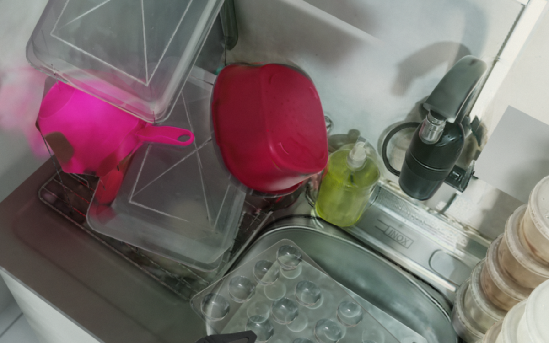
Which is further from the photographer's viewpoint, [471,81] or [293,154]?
[293,154]

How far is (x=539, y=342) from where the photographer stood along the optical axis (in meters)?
0.801

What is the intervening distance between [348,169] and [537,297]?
1.416 feet

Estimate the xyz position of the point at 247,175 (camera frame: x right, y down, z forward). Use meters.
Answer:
(-0.040, 0.006, 1.029)

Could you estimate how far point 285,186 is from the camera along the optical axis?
1075mm

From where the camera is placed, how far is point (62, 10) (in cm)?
92.6

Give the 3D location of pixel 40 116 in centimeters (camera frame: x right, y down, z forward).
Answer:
(-35.4, -8.4, 103.6)

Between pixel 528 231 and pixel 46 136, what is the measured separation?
70.9cm

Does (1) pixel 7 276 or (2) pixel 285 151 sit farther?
(1) pixel 7 276

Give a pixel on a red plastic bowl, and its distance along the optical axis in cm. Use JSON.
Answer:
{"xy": [271, 140], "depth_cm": 102.2}

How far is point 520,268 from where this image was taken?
3.173 feet

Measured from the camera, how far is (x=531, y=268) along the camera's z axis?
94.3cm

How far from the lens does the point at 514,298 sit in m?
1.001

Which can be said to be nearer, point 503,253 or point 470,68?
point 470,68

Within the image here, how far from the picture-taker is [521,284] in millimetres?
1002

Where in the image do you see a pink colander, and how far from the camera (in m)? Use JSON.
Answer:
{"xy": [78, 136], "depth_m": 0.986}

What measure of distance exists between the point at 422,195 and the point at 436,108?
0.336 m

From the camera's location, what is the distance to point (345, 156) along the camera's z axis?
47.32 inches

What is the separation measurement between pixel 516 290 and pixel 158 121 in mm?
592

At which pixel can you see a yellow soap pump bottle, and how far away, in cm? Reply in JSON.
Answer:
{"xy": [353, 191], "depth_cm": 119.0}
